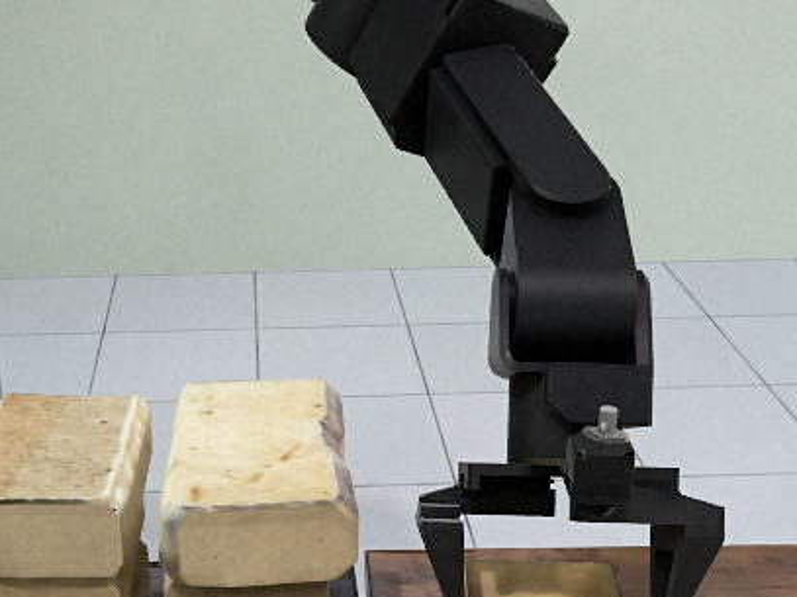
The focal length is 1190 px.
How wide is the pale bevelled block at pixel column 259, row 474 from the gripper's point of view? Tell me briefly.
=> About 4.1in, judging by the image.
